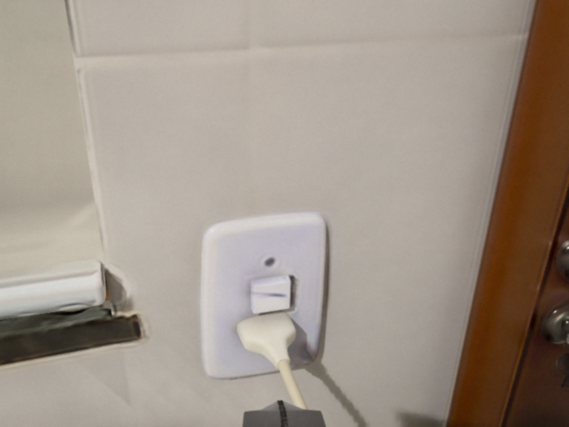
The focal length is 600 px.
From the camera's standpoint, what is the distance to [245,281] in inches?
14.47

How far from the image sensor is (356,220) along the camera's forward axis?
1.246ft

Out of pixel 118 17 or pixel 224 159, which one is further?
pixel 224 159

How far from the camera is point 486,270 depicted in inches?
16.66

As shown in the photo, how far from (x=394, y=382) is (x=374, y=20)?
0.28m

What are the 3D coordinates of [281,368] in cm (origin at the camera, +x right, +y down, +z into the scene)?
(-0.2, 9.1, 34.9)

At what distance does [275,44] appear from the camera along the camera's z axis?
311 millimetres

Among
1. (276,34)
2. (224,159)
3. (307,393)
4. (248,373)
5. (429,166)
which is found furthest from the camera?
(307,393)

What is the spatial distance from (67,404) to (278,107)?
233 mm

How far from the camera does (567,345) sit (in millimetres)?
511

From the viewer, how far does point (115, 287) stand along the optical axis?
0.35m

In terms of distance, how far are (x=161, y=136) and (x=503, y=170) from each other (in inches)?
8.60

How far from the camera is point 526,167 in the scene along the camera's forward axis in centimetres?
38.9

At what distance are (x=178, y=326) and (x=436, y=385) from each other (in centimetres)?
22.5

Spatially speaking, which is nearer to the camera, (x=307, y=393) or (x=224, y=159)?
(x=224, y=159)

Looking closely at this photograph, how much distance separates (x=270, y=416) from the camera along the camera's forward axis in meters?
0.18

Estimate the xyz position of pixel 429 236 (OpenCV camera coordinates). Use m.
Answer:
(0.098, 0.016, 0.404)
